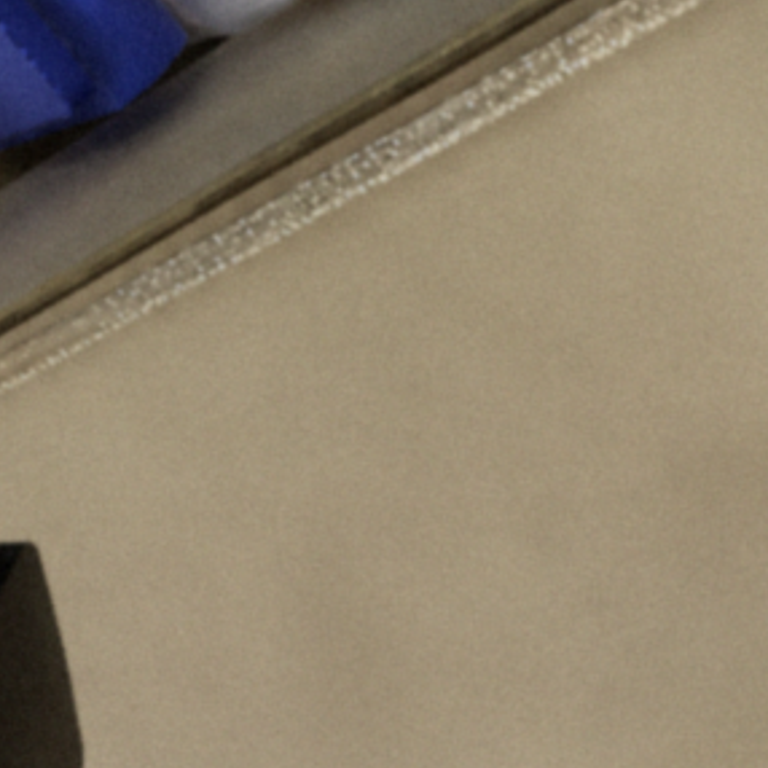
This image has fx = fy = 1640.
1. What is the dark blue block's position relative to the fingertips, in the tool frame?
That's 7.2 centimeters left, 0.6 centimeters up and 10.7 centimeters forward.
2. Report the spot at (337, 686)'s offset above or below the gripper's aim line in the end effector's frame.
Should be 4.4 centimeters down.
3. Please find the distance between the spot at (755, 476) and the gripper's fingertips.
Close to 3.2 centimeters.
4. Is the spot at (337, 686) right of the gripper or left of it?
Left, I think.
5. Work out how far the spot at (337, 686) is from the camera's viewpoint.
Around 17.2 centimeters.
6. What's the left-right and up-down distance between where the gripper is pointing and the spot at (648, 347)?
0.4 centimeters right and 0.4 centimeters up.
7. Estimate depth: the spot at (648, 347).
The camera is 13.7 centimeters from the spot at (648, 347).
